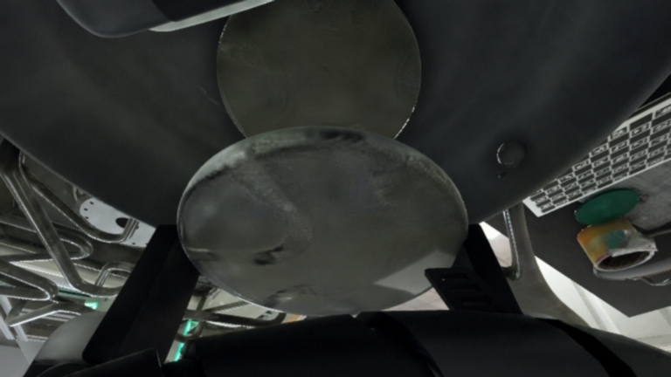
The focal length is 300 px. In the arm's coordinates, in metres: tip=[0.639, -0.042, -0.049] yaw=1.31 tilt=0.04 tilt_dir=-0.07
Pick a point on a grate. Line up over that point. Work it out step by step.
Grate: pixel (62, 203)
Spot straight below the gripper: (324, 137)
Gap right in the picture ~ -0.170 m
Gap up in the picture ~ -0.061 m
Picture right, in the arm's axes = (cos(yaw), sin(yaw)) = (cos(1.31), sin(1.31)) = (0.258, 0.966)
Picture up, in the arm's axes = (-sin(yaw), cos(yaw)) = (-0.966, 0.258)
Move = gap right * picture right + gap up * picture up = -0.170 * (0.258, 0.966) + (-0.061) * (-0.966, 0.258) = (0.015, -0.180) m
Target = tip + move = (0.639, -0.042) + (0.015, -0.180) = (0.654, -0.222) m
Length of the move = sqrt(0.015**2 + (-0.180)**2) = 0.181 m
Already lined up (within 0.02 m)? 0.181 >= 0.02, so no
